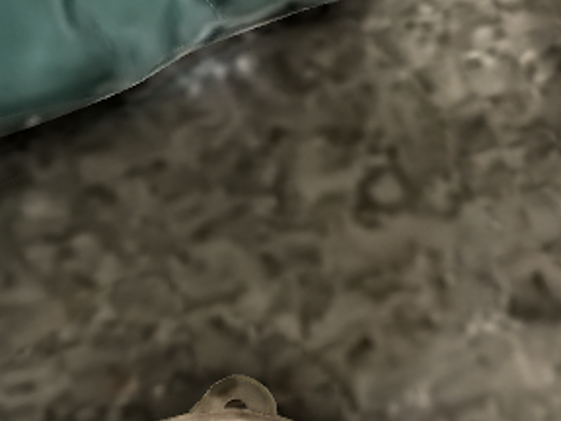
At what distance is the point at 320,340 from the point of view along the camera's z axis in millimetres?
185

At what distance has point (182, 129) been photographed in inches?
8.15

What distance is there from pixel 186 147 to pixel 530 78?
80mm

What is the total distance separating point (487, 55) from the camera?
20.2 centimetres

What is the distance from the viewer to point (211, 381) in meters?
0.186

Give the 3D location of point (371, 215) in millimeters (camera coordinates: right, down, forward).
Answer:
(20, 1, 193)

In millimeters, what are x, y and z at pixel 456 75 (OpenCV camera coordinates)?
(41, -31, 201)

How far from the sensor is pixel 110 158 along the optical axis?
0.680ft

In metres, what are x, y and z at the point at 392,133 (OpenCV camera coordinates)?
(0.025, -0.017, 0.199)

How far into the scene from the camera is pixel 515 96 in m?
0.197

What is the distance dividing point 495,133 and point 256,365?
7.3 centimetres

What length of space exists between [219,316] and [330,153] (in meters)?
0.043

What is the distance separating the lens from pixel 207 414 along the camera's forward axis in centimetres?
16.3

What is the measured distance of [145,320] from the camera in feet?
0.632

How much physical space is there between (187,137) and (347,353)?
6.2cm

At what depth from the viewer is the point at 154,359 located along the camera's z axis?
189 mm
